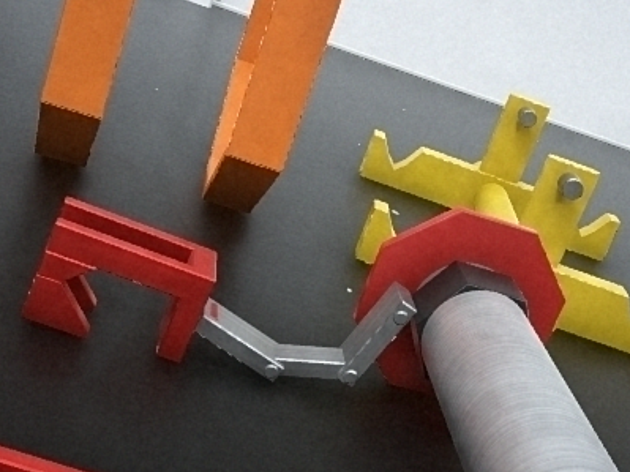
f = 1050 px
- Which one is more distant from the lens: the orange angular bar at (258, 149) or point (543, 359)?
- The orange angular bar at (258, 149) sits farther back.
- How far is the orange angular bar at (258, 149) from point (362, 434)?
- The distance is about 3.1 inches.
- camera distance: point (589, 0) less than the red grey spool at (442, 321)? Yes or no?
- No
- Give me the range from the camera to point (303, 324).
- Its depth is about 9.5 inches.
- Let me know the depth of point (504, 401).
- The camera is 6.5 inches from point (504, 401).
